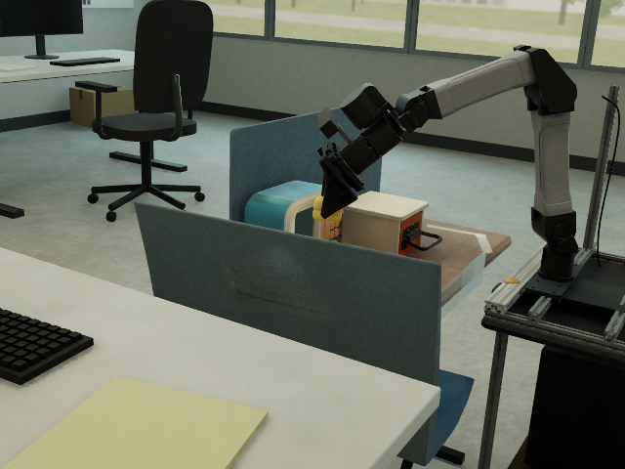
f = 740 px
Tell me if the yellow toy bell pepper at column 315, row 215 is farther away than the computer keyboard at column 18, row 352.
yes

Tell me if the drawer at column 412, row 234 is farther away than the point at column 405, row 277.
yes

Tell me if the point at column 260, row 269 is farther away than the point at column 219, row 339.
yes

